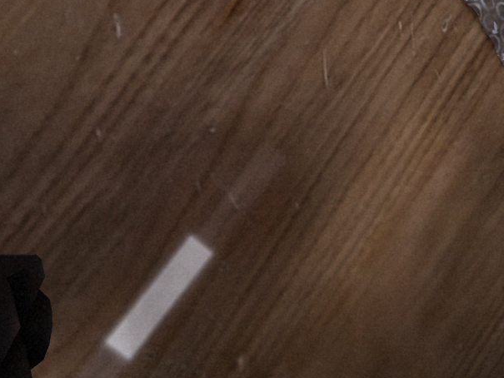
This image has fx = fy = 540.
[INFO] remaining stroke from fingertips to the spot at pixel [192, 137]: 13.3 cm
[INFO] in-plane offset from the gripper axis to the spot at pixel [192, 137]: 2.7 cm left, 3.3 cm down
